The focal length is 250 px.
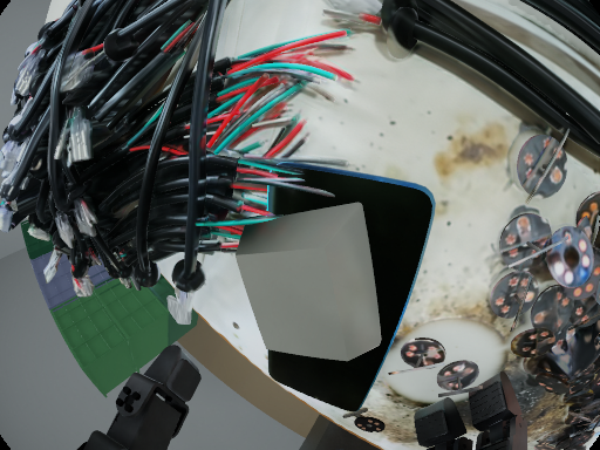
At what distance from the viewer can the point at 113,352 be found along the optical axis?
1.027 metres

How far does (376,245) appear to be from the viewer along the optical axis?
0.330ft

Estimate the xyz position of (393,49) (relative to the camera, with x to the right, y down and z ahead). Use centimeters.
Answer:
(3.3, -6.2, 7.0)

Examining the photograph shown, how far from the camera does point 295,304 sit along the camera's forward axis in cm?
9.9

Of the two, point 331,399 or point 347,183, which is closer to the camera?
point 347,183

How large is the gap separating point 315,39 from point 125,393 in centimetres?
17.0

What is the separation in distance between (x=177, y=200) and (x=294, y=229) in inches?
3.31

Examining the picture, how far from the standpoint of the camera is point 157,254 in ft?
0.632

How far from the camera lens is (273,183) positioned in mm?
111

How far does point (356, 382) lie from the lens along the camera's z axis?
0.131 meters

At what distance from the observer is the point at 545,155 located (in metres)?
0.061

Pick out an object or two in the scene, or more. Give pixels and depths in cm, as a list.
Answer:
- shiny blue spotted disc [575, 250]: 5.6 cm
- grey rectangular block [300, 260]: 9.1 cm
- phone [400, 238]: 9.5 cm
- green crate [86, 336]: 95.6 cm
- black cables [495, 48]: 5.2 cm

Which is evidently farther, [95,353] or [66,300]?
[66,300]

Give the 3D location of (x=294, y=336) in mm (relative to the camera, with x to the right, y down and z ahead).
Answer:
(-2, 51, 106)

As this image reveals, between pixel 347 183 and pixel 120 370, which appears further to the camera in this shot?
pixel 120 370

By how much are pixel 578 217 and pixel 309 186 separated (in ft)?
0.404

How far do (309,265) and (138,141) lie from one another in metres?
0.144

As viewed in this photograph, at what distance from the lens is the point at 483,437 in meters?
0.072
